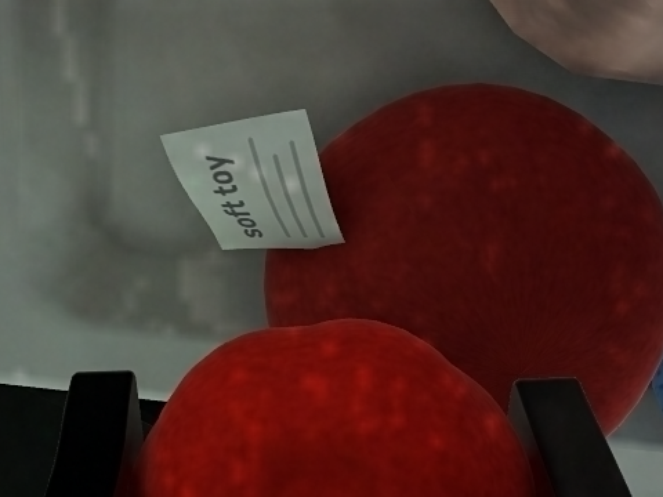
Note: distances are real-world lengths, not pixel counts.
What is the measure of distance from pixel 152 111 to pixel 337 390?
124mm

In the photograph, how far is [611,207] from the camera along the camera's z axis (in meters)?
0.152

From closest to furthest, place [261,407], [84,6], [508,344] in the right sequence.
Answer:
1. [261,407]
2. [508,344]
3. [84,6]

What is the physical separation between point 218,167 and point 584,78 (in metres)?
0.088

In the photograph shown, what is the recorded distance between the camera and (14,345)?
0.213 metres

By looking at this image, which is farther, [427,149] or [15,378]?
[15,378]

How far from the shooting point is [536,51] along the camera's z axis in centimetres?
19.4

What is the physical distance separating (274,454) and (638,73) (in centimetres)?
10.9

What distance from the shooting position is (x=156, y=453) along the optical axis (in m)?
0.092

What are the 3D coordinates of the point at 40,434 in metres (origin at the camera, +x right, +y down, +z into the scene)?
(-0.131, 0.084, 0.431)

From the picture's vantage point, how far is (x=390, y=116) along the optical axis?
0.531 feet

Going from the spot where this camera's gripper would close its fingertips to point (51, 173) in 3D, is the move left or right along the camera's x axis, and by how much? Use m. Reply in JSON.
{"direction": "left", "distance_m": 0.058}

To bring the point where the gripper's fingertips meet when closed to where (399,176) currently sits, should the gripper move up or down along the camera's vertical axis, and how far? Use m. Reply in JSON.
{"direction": "up", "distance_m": 0.034}

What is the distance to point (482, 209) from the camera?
5.77 inches

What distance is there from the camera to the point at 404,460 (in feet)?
0.278

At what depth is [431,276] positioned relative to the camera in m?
0.146

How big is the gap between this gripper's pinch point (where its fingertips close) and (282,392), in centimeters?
3.1

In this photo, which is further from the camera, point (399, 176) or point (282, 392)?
point (399, 176)

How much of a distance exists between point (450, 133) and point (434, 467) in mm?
78

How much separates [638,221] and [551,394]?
0.058 m

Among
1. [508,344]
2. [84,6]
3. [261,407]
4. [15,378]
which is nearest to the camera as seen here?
[261,407]

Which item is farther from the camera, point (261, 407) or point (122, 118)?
point (122, 118)

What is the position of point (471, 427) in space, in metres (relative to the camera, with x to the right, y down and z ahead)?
(0.013, 0.017, 0.091)

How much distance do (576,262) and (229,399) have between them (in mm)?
75

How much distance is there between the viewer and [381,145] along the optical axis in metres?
0.157

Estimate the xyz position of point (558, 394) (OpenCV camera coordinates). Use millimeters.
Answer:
(25, 16, 107)

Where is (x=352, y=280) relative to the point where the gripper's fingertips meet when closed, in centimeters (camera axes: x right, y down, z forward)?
(0.4, -1.8, 3.3)
